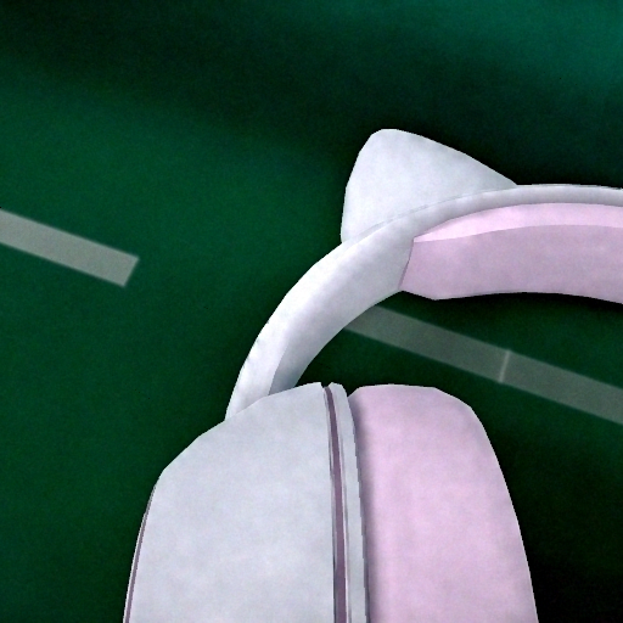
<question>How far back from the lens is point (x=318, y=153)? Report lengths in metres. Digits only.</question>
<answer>0.226</answer>
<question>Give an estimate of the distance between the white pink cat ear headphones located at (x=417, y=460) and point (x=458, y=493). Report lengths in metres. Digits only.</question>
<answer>0.008</answer>
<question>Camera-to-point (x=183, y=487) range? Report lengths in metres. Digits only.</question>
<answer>0.117</answer>
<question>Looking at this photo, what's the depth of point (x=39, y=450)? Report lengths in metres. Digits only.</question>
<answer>0.188</answer>
